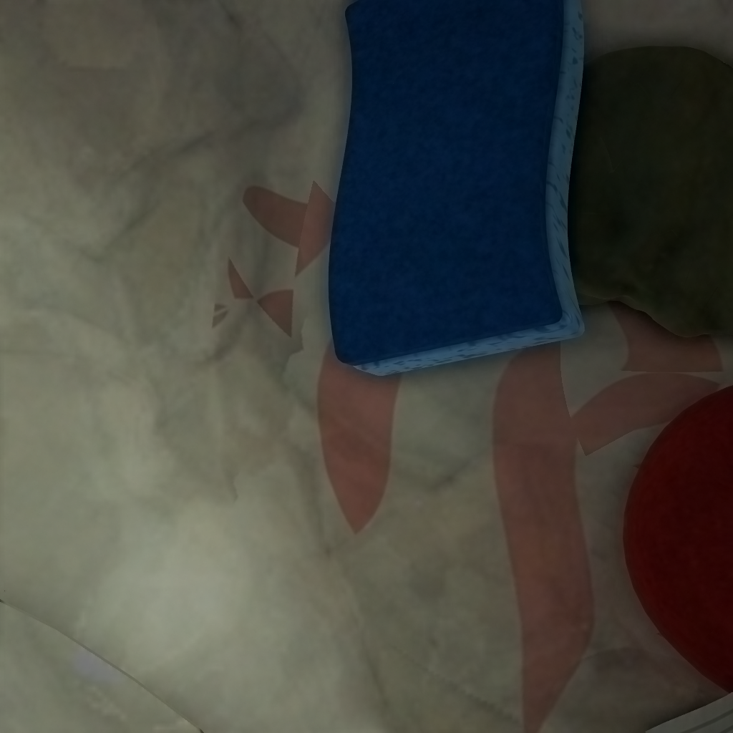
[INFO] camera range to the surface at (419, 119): 8 inches.
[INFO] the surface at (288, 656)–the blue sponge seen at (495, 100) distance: 6 inches.
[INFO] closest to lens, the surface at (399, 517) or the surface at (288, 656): The surface at (288, 656).
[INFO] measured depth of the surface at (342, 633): 8 inches.
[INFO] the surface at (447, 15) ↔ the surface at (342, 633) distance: 6 inches.
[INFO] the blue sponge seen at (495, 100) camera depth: 8 inches.
